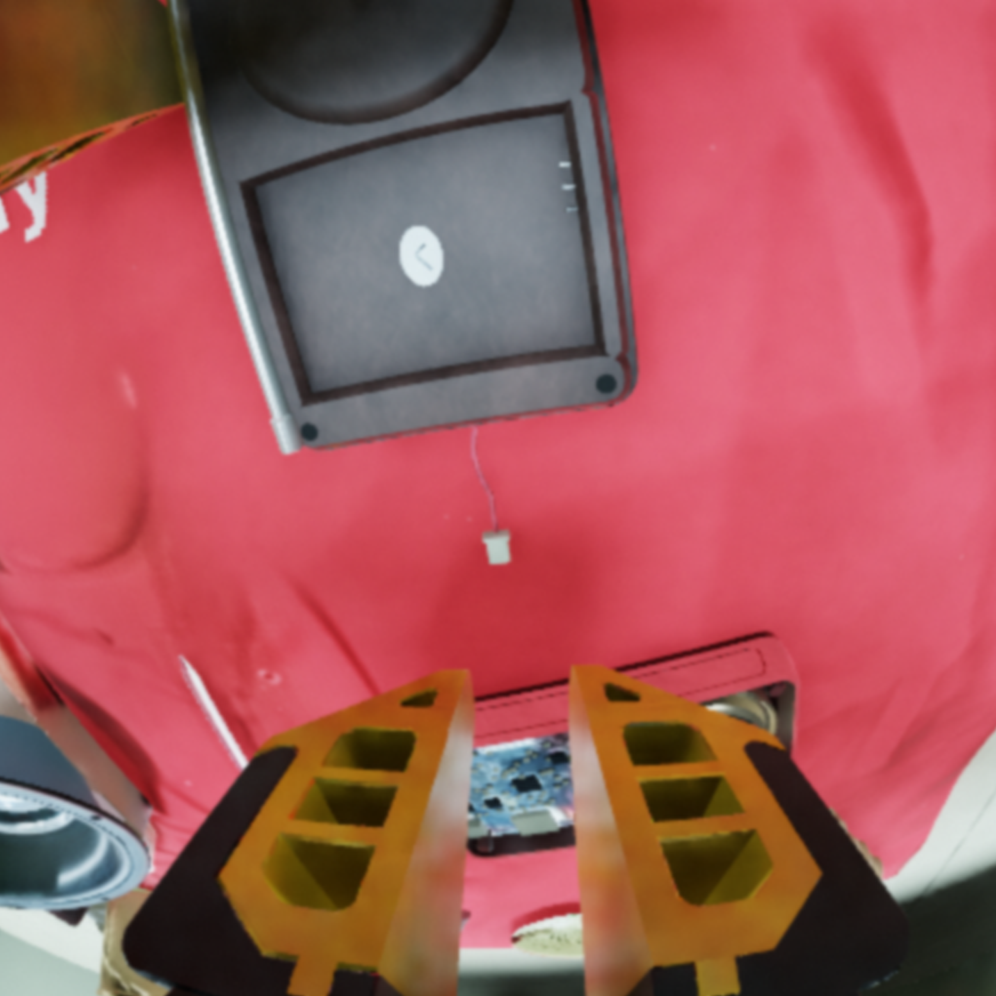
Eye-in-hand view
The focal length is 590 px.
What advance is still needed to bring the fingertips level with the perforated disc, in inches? 1.1
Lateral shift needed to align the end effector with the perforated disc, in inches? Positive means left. -0.8
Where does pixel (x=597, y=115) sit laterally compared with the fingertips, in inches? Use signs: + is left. -0.5
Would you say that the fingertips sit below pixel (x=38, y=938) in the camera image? no
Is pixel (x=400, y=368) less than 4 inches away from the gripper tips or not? yes
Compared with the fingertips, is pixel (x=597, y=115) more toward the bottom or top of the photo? top
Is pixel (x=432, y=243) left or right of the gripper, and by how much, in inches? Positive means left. 0.6
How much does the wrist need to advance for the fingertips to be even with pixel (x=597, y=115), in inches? 1.2
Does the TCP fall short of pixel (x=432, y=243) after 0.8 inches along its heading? yes
